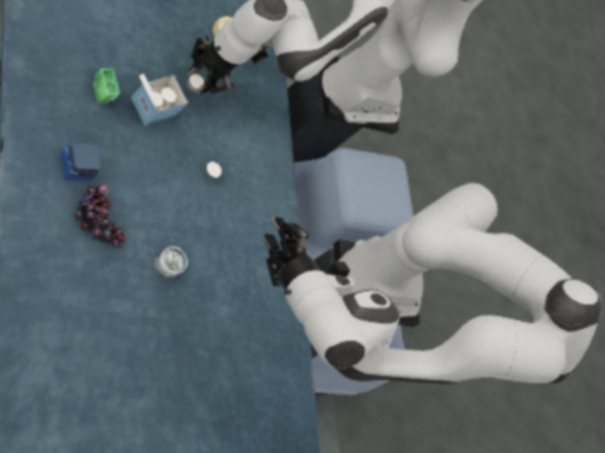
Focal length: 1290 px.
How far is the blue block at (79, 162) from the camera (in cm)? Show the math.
True size ≈ 7.8 cm
Endpoints: (62, 162), (99, 162)
Size in pixels = 99 - 62 = 37 px
Depth = focal length · true size / size in pixels = 1290 · 7.8 / 37 = 271.9 cm
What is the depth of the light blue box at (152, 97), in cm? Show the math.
True size ≈ 10.9 cm
Endpoints: (135, 106), (179, 84)
Size in pixels = √((179 - 135)² + (106 - 84)²) = 49 px
Depth = focal length · true size / size in pixels = 1290 · 10.9 / 49 = 287.0 cm
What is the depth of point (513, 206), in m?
4.395
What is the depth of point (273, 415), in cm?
267.3
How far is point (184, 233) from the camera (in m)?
2.789
